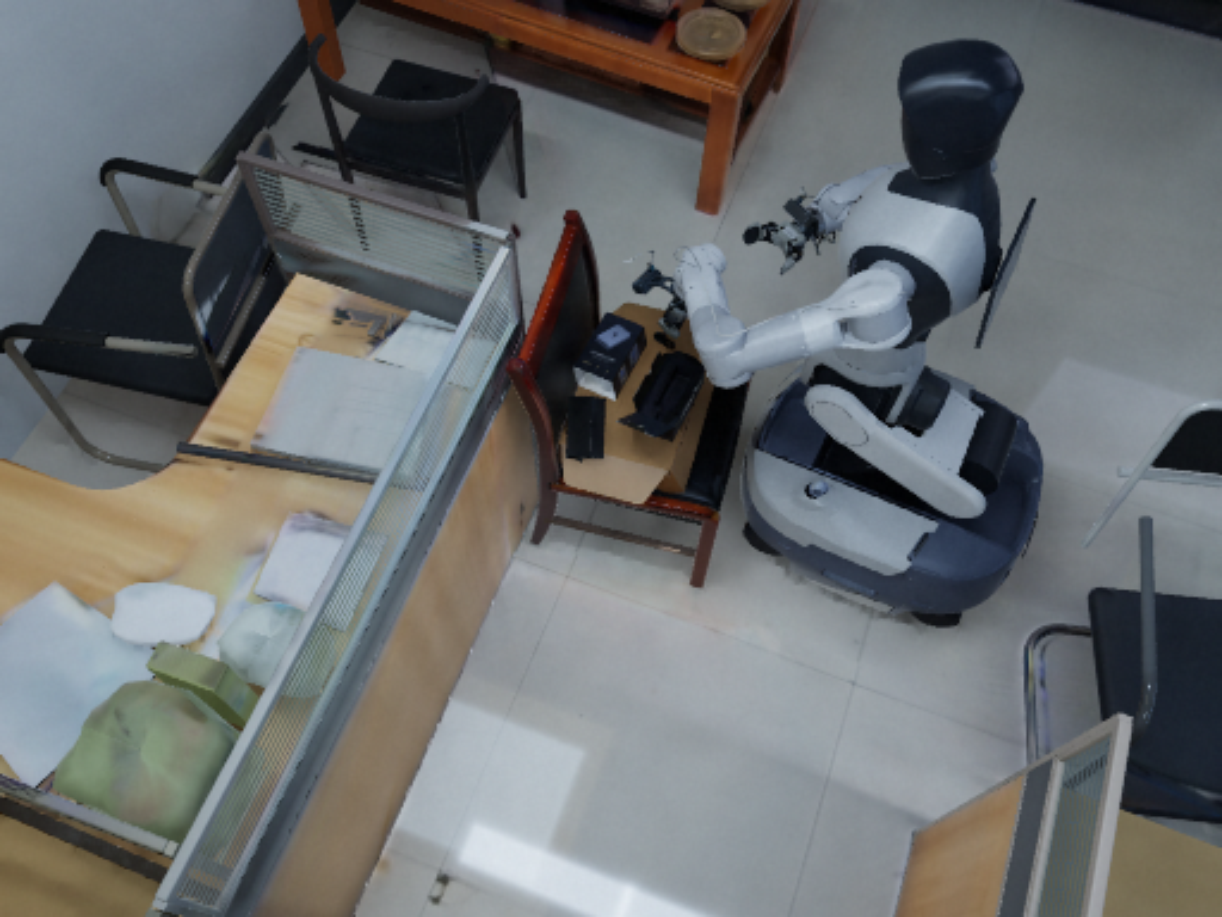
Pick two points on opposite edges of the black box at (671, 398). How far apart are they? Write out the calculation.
Real size ≈ 12.7 cm
Edge pixels: (642, 382), (690, 408)
Size in pixels = √((690 - 642)² + (408 - 382)²) = 55 px
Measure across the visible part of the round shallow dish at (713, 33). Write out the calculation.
Real size ≈ 20.5 cm
Edge pixels: (676, 33), (747, 33)
Size in pixels = 747 - 676 = 71 px
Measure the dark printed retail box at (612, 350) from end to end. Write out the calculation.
Real size ≈ 18.7 cm
Edge pixels: (591, 388), (630, 320)
Size in pixels = √((630 - 591)² + (388 - 320)²) = 78 px
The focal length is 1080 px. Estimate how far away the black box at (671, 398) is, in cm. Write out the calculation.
Depth = focal length · real size / size in pixels = 1080 · 12.7 / 55 = 249.4 cm
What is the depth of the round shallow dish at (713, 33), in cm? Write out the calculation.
Depth = focal length · real size / size in pixels = 1080 · 20.5 / 71 = 311.8 cm
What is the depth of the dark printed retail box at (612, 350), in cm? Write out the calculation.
Depth = focal length · real size / size in pixels = 1080 · 18.7 / 78 = 258.9 cm
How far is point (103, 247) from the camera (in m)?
2.86
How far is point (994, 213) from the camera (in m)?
2.00
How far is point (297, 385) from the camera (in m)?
2.26
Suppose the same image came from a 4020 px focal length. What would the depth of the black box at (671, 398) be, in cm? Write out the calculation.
Depth = focal length · real size / size in pixels = 4020 · 12.7 / 55 = 928.3 cm
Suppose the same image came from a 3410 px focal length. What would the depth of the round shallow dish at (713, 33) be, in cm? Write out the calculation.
Depth = focal length · real size / size in pixels = 3410 · 20.5 / 71 = 984.6 cm
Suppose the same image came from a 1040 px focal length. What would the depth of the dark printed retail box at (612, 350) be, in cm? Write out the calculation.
Depth = focal length · real size / size in pixels = 1040 · 18.7 / 78 = 249.3 cm
